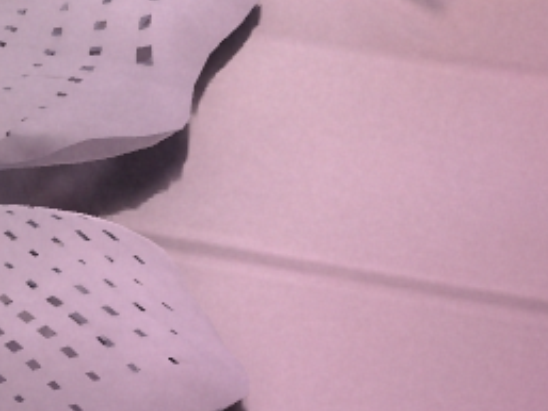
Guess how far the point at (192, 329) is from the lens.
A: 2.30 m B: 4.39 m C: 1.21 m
C
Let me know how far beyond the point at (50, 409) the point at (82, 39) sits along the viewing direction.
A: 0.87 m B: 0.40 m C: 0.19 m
C
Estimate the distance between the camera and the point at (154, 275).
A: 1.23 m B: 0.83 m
A
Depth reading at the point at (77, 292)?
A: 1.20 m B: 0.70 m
A
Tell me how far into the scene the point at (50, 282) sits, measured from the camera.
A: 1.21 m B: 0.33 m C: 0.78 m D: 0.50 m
A
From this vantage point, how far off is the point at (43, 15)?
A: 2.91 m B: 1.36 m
B
